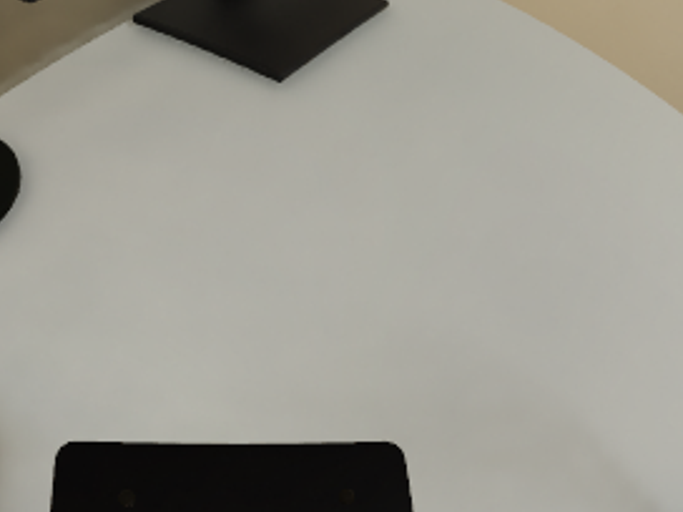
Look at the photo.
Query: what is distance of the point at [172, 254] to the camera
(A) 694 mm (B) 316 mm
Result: (B) 316 mm
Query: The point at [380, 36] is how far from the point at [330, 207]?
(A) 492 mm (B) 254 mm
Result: (B) 254 mm
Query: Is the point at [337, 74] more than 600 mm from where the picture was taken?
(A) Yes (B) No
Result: (B) No
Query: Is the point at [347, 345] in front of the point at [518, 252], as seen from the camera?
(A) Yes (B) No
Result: (A) Yes
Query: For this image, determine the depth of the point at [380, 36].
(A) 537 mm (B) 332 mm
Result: (A) 537 mm
